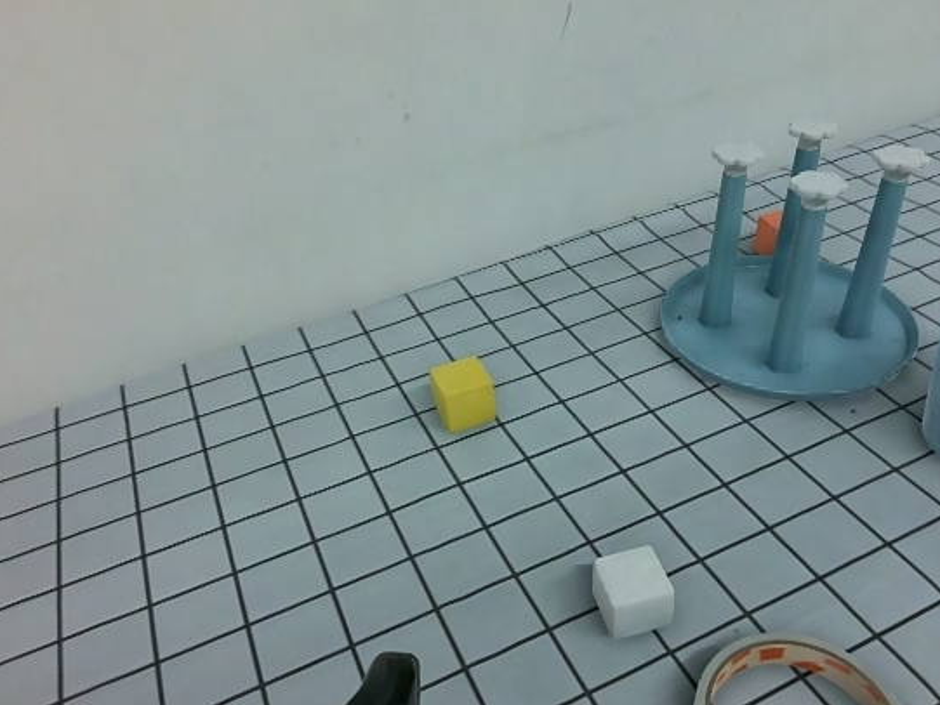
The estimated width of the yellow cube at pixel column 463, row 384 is 4.1 cm.
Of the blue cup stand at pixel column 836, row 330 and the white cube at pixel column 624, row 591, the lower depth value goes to the white cube.
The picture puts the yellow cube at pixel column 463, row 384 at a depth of 49.0 cm.
